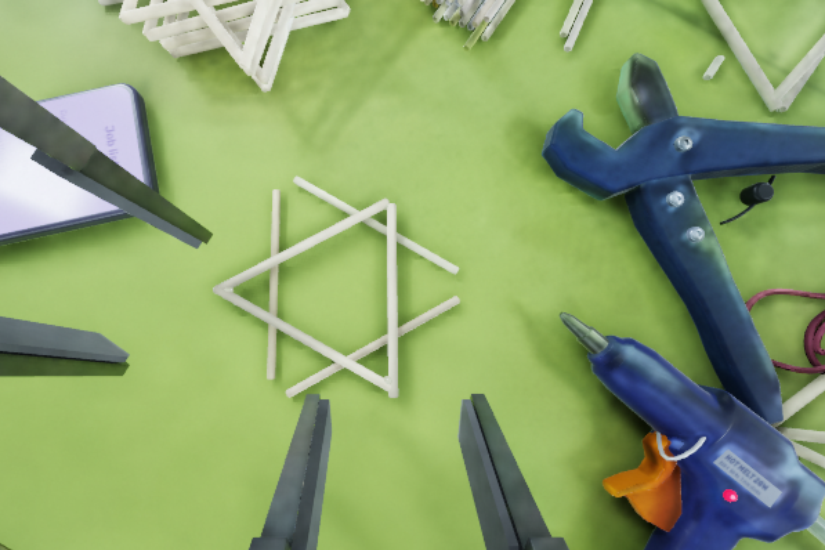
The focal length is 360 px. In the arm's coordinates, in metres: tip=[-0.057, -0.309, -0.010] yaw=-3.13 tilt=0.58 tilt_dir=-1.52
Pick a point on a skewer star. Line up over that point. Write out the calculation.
Skewer star: at (253, 54)
Spot straight below the gripper: (390, 384)
Error right in the image ≈ -0.064 m
Error up in the image ≈ 0.154 m
Image right, in the arm's axes = (cos(yaw), sin(yaw)) = (cos(-3.13), sin(-3.13)) = (-1.000, -0.012)
Image up, in the arm's axes = (-sin(yaw), cos(yaw)) = (0.012, -1.000)
Move = error right × image right + error up × image up = -0.064 × (-1.000, -0.012) + 0.154 × (0.012, -1.000) = (0.066, -0.153) m
New position = tip + move = (-0.057, -0.309) + (0.066, -0.153) = (0.009, -0.462) m
Distance to move = √(0.066² + (-0.153)²) = 0.167 m
Lined up already (within 0.02 m)? 0.167 ≥ 0.02, so no
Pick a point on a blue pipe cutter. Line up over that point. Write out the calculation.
Blue pipe cutter: at (652, 165)
Spot straight below the gripper: (390, 384)
Error right in the image ≈ 0.127 m
Error up in the image ≈ 0.107 m
Image right, in the arm's axes = (cos(yaw), sin(yaw)) = (cos(-3.13), sin(-3.13)) = (-1.000, -0.012)
Image up, in the arm's axes = (-sin(yaw), cos(yaw)) = (0.012, -1.000)
Move = error right × image right + error up × image up = 0.127 × (-1.000, -0.012) + 0.107 × (0.012, -1.000) = (-0.126, -0.109) m
New position = tip + move = (-0.057, -0.309) + (-0.126, -0.109) = (-0.183, -0.418) m
Distance to move = √((-0.126)² + (-0.109)²) = 0.167 m
Lined up already (within 0.02 m)? 0.167 ≥ 0.02, so no
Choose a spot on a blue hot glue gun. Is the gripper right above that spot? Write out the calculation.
Blue hot glue gun: at (686, 474)
Spot straight below the gripper: (390, 384)
Error right in the image ≈ 0.132 m
Error up in the image ≈ -0.038 m
Image right, in the arm's axes = (cos(yaw), sin(yaw)) = (cos(-3.13), sin(-3.13)) = (-1.000, -0.012)
Image up, in the arm's axes = (-sin(yaw), cos(yaw)) = (0.012, -1.000)
Move = error right × image right + error up × image up = 0.132 × (-1.000, -0.012) + (-0.038) × (0.012, -1.000) = (-0.132, 0.036) m
New position = tip + move = (-0.057, -0.309) + (-0.132, 0.036) = (-0.189, -0.273) m
Distance to move = √((-0.132)² + 0.036²) = 0.137 m
Lined up (within 0.02 m)? 0.137 ≥ 0.02, so no
